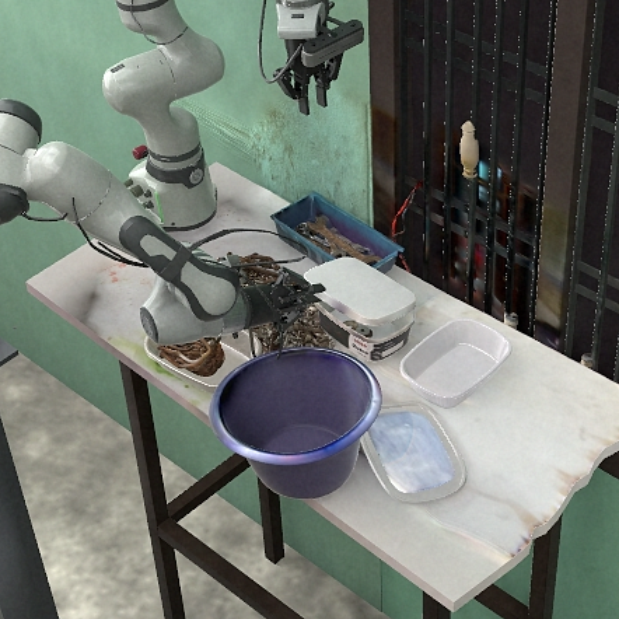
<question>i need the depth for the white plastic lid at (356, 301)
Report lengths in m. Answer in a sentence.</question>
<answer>The white plastic lid at (356, 301) has a depth from the camera of 2.69m.</answer>
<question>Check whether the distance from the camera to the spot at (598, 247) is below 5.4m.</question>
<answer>Yes.</answer>
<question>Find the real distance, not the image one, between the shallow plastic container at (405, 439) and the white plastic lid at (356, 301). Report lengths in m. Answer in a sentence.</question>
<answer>As the crow flies, the shallow plastic container at (405, 439) to the white plastic lid at (356, 301) is 0.28m.</answer>
